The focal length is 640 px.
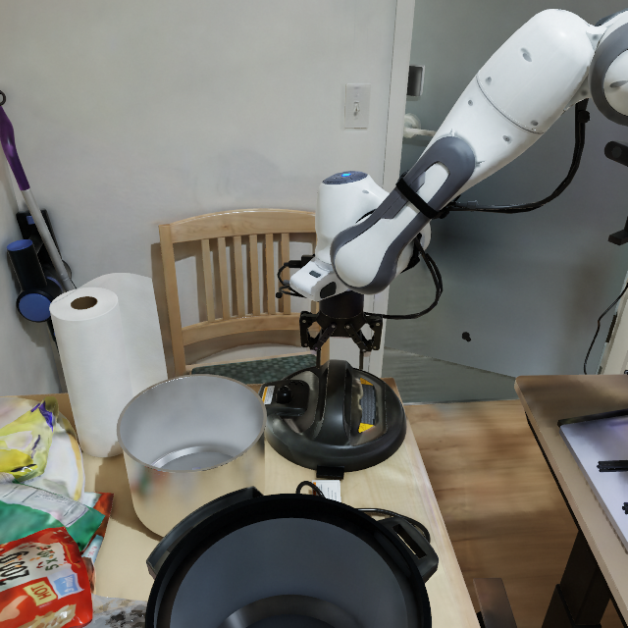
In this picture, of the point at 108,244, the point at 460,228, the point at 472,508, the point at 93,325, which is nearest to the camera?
the point at 93,325

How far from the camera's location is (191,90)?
1611mm

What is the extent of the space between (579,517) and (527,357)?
1.607 metres

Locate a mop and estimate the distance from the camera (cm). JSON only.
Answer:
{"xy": [15, 165], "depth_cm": 152.3}

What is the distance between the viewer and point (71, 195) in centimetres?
172.0

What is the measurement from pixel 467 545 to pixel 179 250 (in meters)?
1.212

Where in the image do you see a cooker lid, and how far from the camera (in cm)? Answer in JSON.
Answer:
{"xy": [335, 401], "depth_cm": 110.7}

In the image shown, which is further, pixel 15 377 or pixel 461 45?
pixel 461 45

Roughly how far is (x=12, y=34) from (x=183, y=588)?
1.385 meters

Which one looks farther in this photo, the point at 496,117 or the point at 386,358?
the point at 386,358

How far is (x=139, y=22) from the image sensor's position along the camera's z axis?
1517 mm

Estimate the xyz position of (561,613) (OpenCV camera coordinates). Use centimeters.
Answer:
(45.5, 55.1, 117.3)

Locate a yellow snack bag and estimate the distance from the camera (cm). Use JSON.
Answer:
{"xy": [15, 439], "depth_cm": 105.5}

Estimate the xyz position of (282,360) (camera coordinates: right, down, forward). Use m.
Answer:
(-0.093, 0.137, 1.870)

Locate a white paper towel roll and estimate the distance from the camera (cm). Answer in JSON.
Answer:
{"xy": [94, 324], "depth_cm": 97.5}

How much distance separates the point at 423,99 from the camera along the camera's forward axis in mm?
2182

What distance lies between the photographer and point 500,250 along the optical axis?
2338 millimetres

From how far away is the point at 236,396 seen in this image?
3.433 feet

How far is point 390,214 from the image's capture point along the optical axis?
0.818 meters

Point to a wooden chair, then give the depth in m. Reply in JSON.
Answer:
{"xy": [210, 224], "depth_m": 1.750}

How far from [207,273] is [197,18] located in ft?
2.149

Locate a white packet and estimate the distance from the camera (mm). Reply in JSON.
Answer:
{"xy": [69, 473], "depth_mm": 1035}

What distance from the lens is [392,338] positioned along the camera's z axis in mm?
2706
